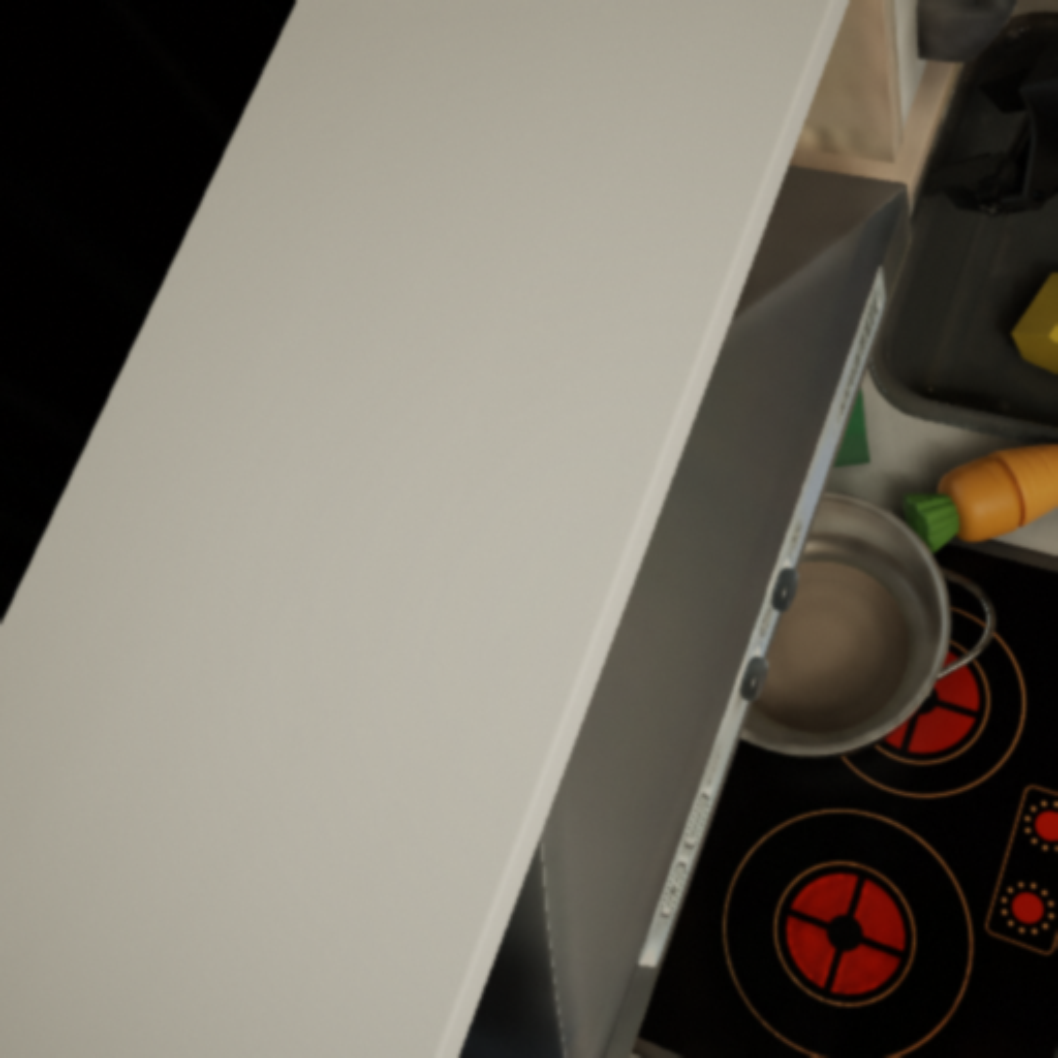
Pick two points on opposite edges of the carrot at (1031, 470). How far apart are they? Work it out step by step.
Real span ≈ 3.1 cm
Opposite edges: (1022, 448), (1049, 511)
Span in pixels = √((1049 - 1022)² + (511 - 448)²) = 69 px
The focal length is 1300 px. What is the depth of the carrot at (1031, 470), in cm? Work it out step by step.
Depth = focal length × real span / span in pixels = 1300 × 3.1 / 69 = 58.4 cm
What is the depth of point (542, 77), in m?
0.282
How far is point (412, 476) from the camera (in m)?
0.260
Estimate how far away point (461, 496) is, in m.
0.255
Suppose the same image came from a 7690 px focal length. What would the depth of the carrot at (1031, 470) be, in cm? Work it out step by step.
Depth = focal length × real span / span in pixels = 7690 × 3.1 / 69 = 345.5 cm
